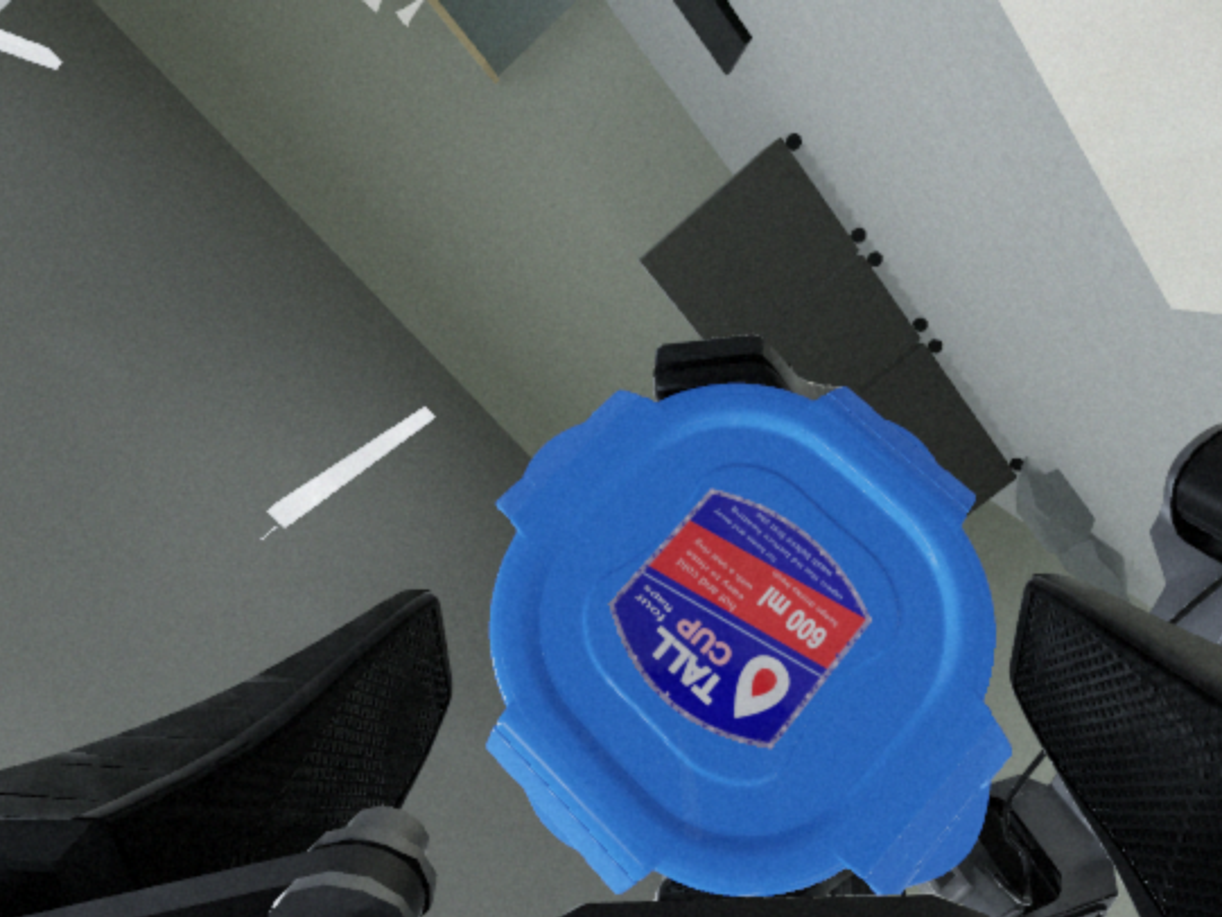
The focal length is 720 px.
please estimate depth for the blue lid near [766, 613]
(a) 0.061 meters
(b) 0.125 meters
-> b
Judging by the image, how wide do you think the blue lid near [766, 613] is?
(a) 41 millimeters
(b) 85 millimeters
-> b
